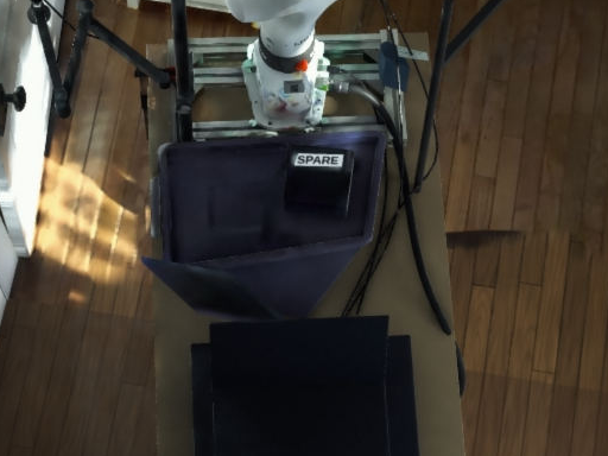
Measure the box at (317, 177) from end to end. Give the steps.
Actual size ≈ 13.9 cm
Endpoints: (313, 214), (321, 146)
Size in pixels = √((321 − 313)² + (214 − 146)²) = 68 px
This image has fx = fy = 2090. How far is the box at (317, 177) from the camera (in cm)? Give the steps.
Distance = focal length × actual size ÷ size in pixels = 2090 × 13.9 ÷ 68 = 427.2 cm
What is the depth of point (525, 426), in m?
5.020
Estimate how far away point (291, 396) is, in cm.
409.8
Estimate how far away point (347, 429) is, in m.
4.074
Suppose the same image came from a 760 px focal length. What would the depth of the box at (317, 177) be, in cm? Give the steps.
Distance = focal length × actual size ÷ size in pixels = 760 × 13.9 ÷ 68 = 155.4 cm
